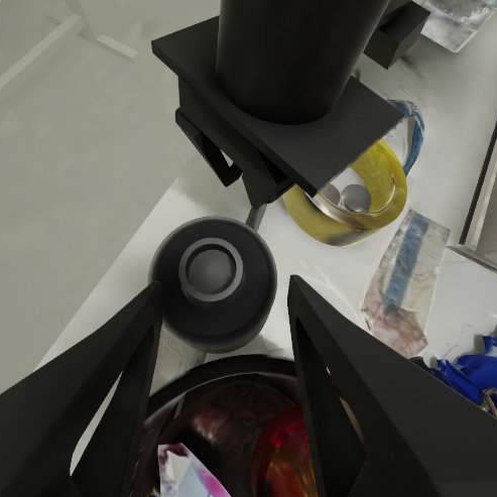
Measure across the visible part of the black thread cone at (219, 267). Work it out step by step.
Actual size ≈ 5.8 cm
Opposite edges: (183, 341), (242, 222)
Size in pixels = √((242 − 183)² + (341 − 222)²) = 133 px
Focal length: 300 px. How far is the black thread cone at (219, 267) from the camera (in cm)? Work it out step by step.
Distance = focal length × actual size ÷ size in pixels = 300 × 5.8 ÷ 133 = 13.1 cm
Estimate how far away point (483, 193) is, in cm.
28.1
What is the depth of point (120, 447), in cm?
8.1
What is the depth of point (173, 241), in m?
0.139
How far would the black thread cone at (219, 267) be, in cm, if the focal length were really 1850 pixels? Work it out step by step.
Distance = focal length × actual size ÷ size in pixels = 1850 × 5.8 ÷ 133 = 80.7 cm
